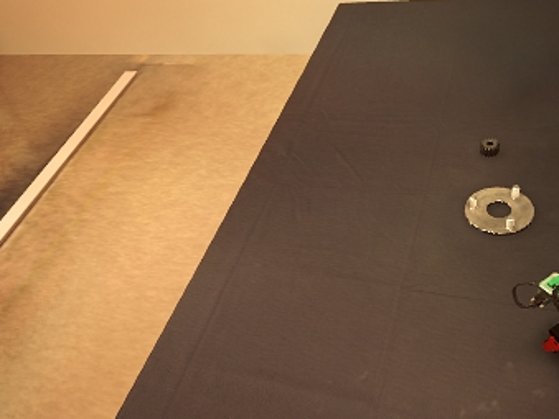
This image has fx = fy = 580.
Question: what depth is the silver carrier @ (479, 203) at
Answer: 1.24 m.

Question: The point at (139, 256) — depth?
Answer: 2.64 m.

Question: If I'm looking through this camera, how far away is the point at (269, 378)?
Answer: 1.05 m.

